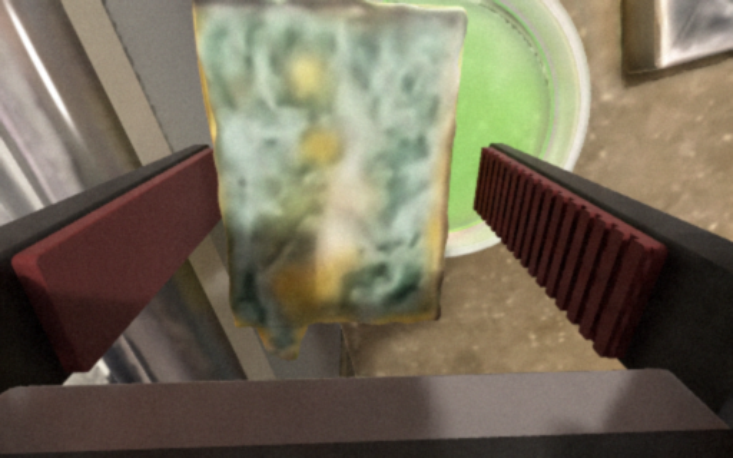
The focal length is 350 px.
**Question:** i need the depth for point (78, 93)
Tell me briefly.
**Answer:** Point (78, 93) sits 10.4cm from the camera.

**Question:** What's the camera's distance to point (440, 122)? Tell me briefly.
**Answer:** The range from the camera to point (440, 122) is 9.6cm.

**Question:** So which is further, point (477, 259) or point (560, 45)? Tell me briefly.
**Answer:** Depth comparison of point (477, 259) and point (560, 45): the farther is point (477, 259).

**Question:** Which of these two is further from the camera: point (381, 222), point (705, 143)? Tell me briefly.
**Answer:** When point (381, 222) and point (705, 143) are compared by camera distance, the farther is point (705, 143).

